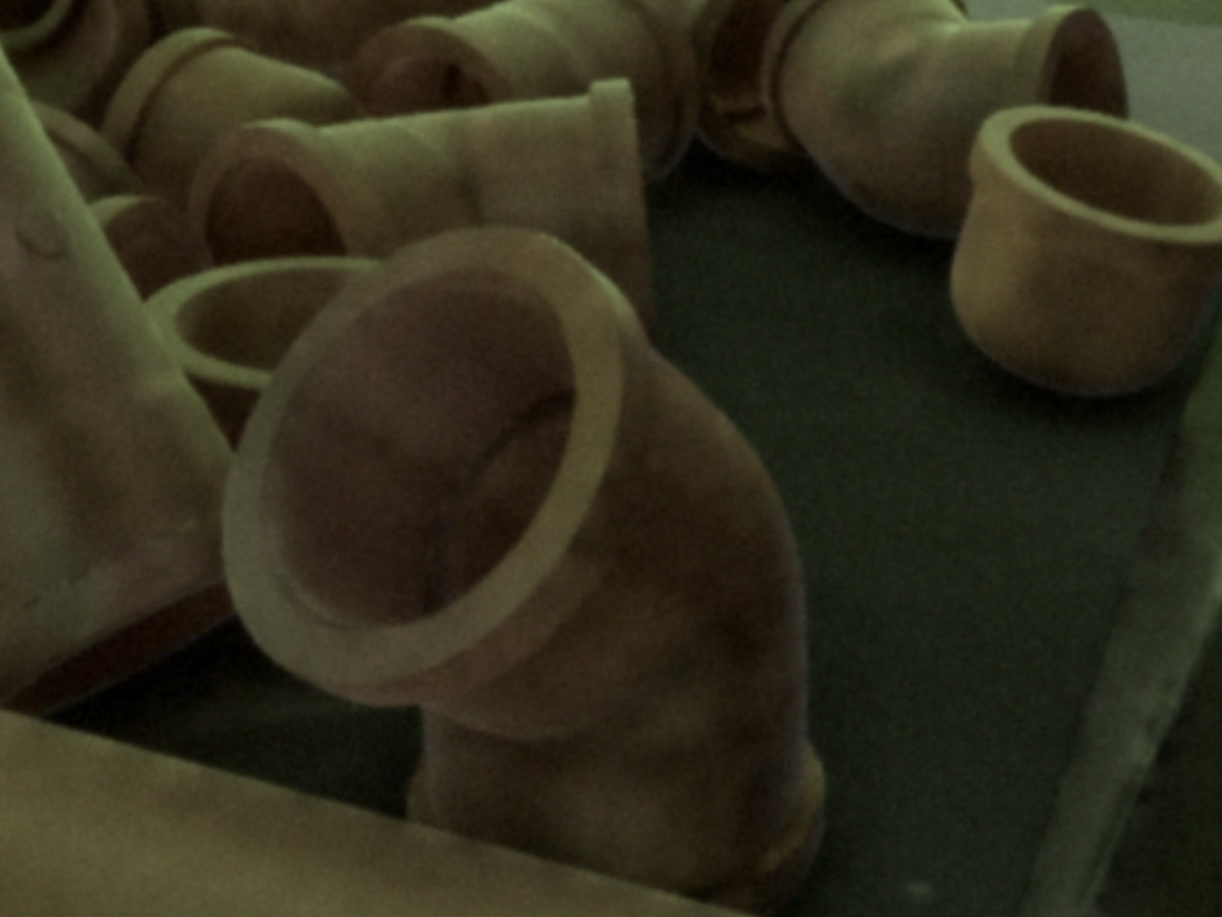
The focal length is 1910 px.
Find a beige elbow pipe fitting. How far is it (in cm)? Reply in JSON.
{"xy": [416, 506], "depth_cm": 15.6}
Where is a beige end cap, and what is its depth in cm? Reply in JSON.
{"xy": [1048, 232], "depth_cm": 22.8}
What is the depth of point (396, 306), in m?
0.145
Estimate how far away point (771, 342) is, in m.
0.259
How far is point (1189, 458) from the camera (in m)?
0.234
